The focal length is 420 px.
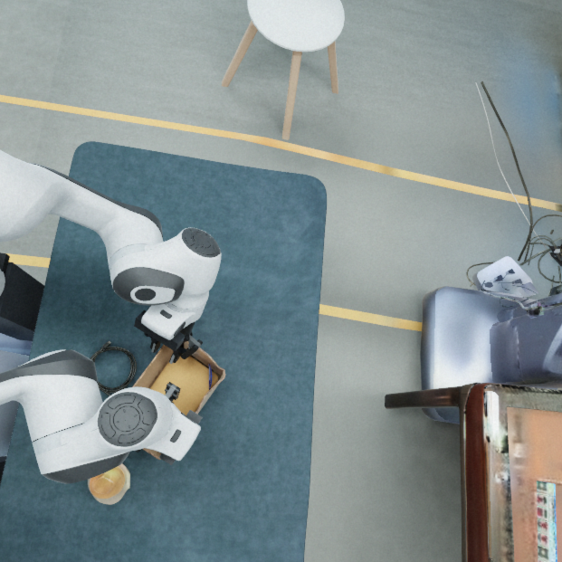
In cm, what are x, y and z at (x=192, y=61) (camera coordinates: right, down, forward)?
(-44.7, -110.0, 226.2)

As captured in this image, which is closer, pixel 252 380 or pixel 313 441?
pixel 252 380

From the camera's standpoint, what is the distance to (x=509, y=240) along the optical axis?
2.221 meters

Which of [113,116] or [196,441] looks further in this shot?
[113,116]

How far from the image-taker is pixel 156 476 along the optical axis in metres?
0.969

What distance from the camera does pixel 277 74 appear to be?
2.318 m

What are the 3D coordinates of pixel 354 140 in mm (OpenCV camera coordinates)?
(391, -716, 2265)

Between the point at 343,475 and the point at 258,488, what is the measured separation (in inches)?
34.41

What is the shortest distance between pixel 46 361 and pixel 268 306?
25.42 inches

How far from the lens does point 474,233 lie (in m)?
2.201

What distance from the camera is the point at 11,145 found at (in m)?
1.978

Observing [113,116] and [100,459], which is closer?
[100,459]

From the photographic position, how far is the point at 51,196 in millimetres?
573

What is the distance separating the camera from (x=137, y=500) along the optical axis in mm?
947

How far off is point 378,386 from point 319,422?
0.325 m

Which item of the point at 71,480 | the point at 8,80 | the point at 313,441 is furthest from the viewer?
the point at 8,80

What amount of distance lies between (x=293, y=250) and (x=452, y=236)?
1306mm

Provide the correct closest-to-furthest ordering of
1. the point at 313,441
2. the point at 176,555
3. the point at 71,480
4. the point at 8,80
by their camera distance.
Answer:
the point at 71,480 < the point at 176,555 < the point at 313,441 < the point at 8,80

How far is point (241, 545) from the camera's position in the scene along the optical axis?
947 millimetres

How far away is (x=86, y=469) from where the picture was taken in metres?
0.535

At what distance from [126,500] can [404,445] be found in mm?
1282

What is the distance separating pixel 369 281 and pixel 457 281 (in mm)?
468

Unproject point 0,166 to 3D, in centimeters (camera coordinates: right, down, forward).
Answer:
(-32.2, -12.6, 50.5)
